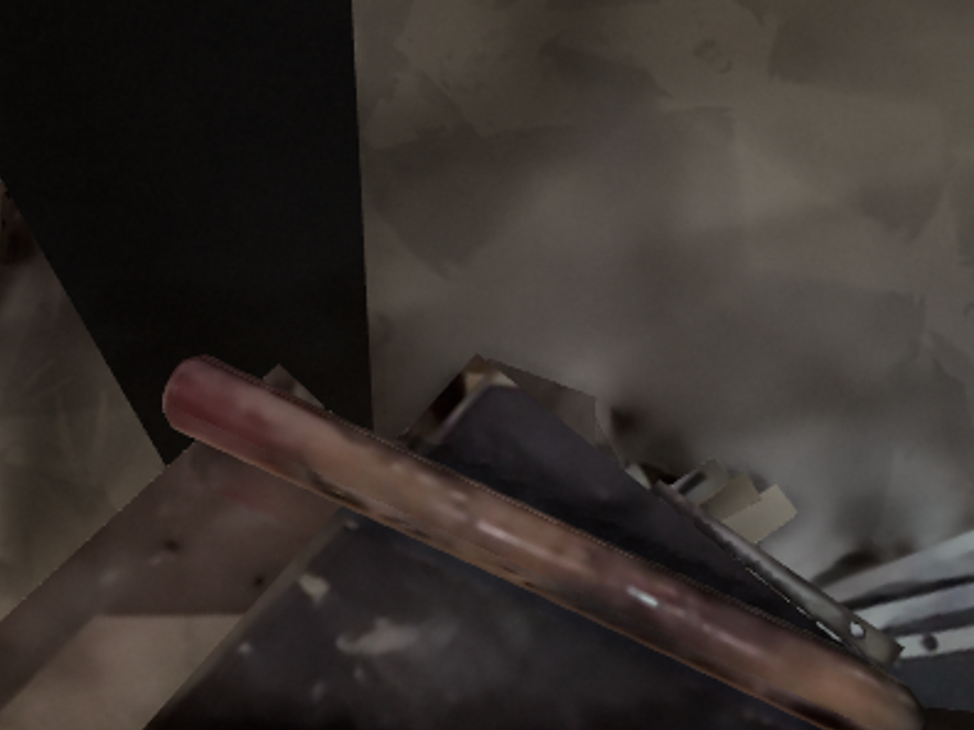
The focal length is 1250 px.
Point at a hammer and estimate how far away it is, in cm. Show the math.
Position in the image: (350, 453)
Edge pixels: (583, 616), (614, 544)
Size in pixels = √((614 - 583)² + (616 - 544)²) = 78 px
True size ≈ 3.0 cm
Distance = focal length × true size / size in pixels = 1250 × 3.0 / 78 = 48.1 cm
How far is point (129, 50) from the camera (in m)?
0.426
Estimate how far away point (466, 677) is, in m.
0.489
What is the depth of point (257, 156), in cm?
51.4
